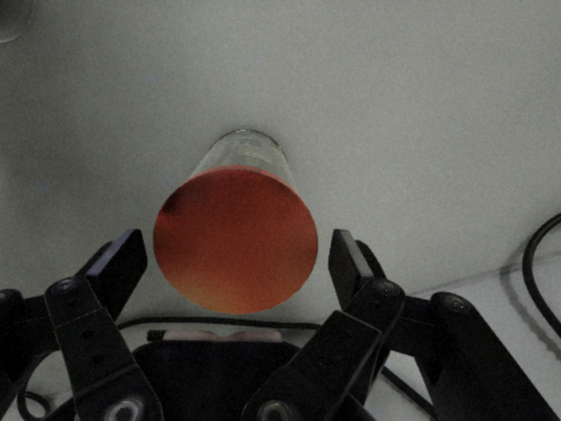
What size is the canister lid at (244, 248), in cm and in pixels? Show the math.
Physical size ≈ 7.6 cm
Edges: (181, 185), (292, 296)
Size in pixels = √((292 - 181)² + (296 - 185)²) = 157 px
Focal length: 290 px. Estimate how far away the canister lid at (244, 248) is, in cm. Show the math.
Distance = focal length × physical size / size in pixels = 290 × 7.6 / 157 = 14.0 cm
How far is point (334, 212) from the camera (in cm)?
27.4
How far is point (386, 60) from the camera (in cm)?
22.4
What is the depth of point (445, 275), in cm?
30.0
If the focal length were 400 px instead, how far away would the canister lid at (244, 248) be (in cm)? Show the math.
Distance = focal length × physical size / size in pixels = 400 × 7.6 / 157 = 19.4 cm
